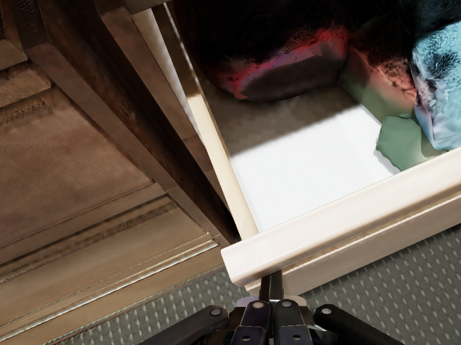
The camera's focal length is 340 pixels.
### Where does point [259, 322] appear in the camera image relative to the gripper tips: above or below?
In the camera image, point [259, 322] is below the gripper tips.

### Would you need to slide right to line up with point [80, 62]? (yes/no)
no

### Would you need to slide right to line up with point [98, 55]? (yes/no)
no

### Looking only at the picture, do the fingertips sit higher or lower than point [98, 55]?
In the picture, the fingertips appear lower than point [98, 55].

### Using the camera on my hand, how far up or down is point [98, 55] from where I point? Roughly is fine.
I'd say 16 centimeters up.

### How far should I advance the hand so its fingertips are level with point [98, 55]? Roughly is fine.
19 centimeters more.

